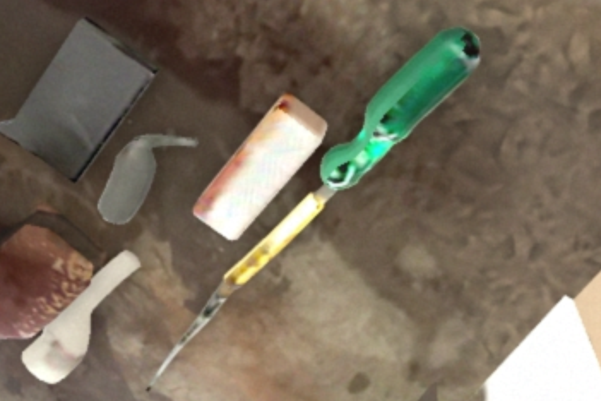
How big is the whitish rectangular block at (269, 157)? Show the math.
True size ≈ 9.7 cm
Opposite edges: (213, 227), (309, 108)
Apparent size = √((309 − 213)² + (227 − 108)²) = 153 px
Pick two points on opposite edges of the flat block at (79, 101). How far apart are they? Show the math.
True size ≈ 5.3 cm
Opposite edges: (43, 74), (116, 128)
Apparent size = √((116 − 43)² + (128 − 74)²) = 91 px
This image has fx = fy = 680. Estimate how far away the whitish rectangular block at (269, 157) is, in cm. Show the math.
Distance from the camera = focal length × true size ÷ apparent size = 680 × 9.7 ÷ 153 = 43.1 cm
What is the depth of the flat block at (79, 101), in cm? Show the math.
Distance from the camera = focal length × true size ÷ apparent size = 680 × 5.3 ÷ 91 = 39.6 cm
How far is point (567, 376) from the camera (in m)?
0.416
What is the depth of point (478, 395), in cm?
48.8
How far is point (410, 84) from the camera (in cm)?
36.7
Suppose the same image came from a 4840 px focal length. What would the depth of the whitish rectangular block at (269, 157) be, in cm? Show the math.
Distance from the camera = focal length × true size ÷ apparent size = 4840 × 9.7 ÷ 153 = 306.8 cm
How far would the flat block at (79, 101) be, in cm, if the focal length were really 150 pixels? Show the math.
Distance from the camera = focal length × true size ÷ apparent size = 150 × 5.3 ÷ 91 = 8.7 cm
